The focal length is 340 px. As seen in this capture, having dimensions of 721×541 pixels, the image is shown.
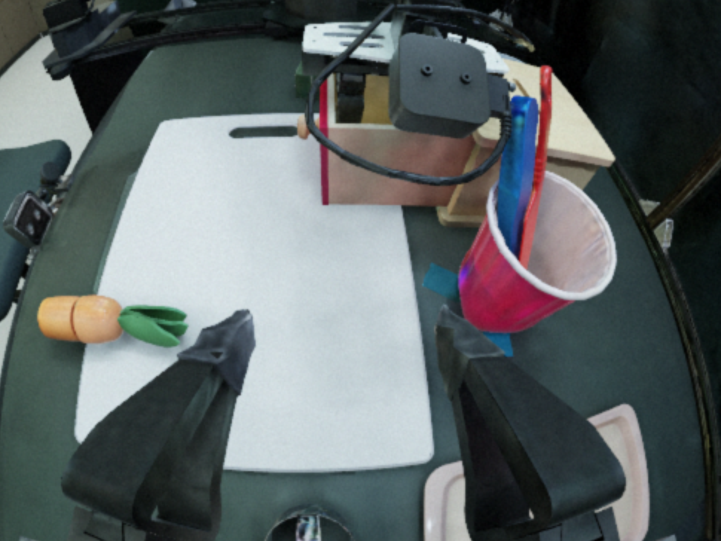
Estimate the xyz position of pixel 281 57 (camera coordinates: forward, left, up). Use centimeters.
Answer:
(44.4, 11.7, 32.4)

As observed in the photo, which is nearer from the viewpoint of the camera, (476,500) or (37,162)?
(476,500)

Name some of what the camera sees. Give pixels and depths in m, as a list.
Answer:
- orange cylinder (55, 317): 0.187 m
- red cup (503, 283): 0.196 m
- red toy knife (525, 237): 0.205 m

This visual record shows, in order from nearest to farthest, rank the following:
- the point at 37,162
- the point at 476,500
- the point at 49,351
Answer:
1. the point at 476,500
2. the point at 49,351
3. the point at 37,162

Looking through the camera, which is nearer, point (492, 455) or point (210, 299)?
point (492, 455)

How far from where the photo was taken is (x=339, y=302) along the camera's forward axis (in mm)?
264

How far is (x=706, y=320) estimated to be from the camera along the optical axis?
264 millimetres

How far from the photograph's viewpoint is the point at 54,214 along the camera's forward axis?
27.3 cm

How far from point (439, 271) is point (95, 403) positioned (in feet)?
1.005

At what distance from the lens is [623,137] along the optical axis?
0.383m

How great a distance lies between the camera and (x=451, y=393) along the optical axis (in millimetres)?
103

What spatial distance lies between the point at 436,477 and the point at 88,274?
1.104ft

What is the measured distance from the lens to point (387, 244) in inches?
11.58

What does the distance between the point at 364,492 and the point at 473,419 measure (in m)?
0.159

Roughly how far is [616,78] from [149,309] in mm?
651

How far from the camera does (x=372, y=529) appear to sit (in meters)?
0.192

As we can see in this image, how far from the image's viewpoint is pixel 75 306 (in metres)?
0.193

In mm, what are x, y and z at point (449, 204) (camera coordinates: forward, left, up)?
(310, -84, 61)
